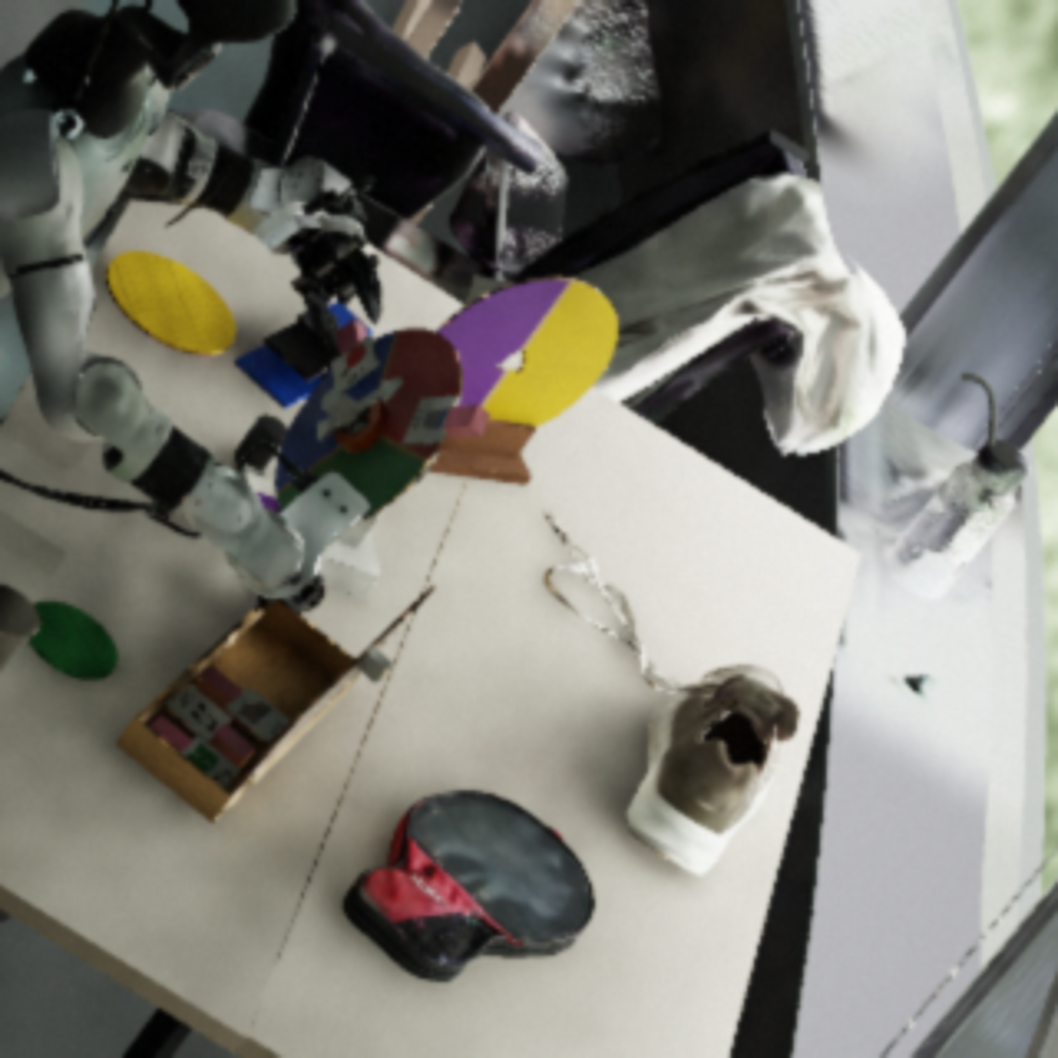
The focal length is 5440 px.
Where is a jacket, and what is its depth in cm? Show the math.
Position in the image: (722, 272)
Endpoints: (674, 221), (800, 452)
Apparent size = sqrt((800 - 674)**2 + (452 - 221)**2) = 263 px
True size ~ 28.0 cm
Distance = focal length * true size / apparent size = 5440 * 28.0 / 263 = 579.2 cm
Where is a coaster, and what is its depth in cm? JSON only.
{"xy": [81, 659], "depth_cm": 444.4}
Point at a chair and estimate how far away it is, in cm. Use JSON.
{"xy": [471, 117], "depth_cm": 572.4}
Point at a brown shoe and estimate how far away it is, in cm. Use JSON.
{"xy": [719, 745], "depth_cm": 465.2}
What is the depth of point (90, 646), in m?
4.46
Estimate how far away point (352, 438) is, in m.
4.65
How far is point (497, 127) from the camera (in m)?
5.74
